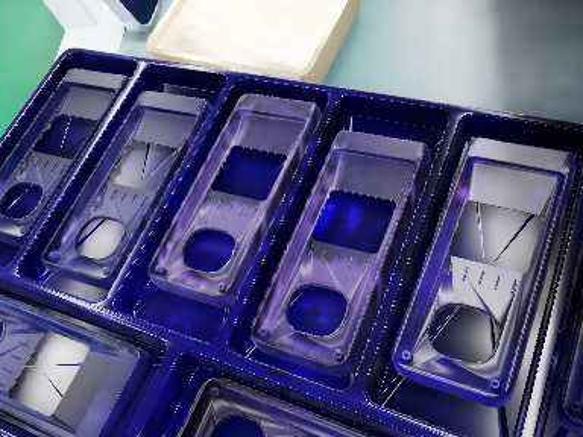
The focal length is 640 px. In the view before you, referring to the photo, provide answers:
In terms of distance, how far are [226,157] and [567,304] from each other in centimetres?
16.4

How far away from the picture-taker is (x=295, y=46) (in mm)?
323

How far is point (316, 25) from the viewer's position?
326 millimetres

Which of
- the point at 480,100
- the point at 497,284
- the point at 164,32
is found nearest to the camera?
the point at 497,284

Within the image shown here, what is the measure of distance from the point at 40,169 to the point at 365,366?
0.20 m

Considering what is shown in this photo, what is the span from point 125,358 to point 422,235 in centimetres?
12.6

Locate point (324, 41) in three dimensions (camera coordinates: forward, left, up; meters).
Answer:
(0.313, -0.016, 0.087)

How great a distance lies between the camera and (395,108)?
283 millimetres

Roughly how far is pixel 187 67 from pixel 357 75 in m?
0.09

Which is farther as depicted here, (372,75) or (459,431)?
(372,75)

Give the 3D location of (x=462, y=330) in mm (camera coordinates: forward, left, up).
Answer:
(233, -63, -41)

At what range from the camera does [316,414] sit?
0.22 m

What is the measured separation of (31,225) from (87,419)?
0.345 feet

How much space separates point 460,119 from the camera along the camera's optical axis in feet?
0.87

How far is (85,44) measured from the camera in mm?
391

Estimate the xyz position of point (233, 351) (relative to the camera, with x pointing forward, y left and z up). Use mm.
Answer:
(243, 22, -50)

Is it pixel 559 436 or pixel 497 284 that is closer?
pixel 559 436

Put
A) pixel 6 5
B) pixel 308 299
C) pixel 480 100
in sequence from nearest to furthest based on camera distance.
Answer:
1. pixel 308 299
2. pixel 480 100
3. pixel 6 5

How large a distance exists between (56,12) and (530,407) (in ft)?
1.12

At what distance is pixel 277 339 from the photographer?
247 mm

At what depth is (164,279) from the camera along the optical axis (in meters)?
0.27

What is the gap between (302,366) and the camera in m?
0.24
